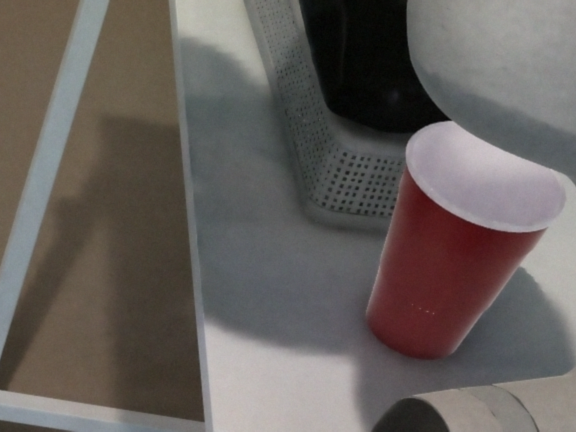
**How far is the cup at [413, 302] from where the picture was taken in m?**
1.65

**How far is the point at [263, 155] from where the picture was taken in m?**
1.79

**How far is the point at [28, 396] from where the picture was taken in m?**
2.60

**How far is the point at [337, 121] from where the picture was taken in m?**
1.73

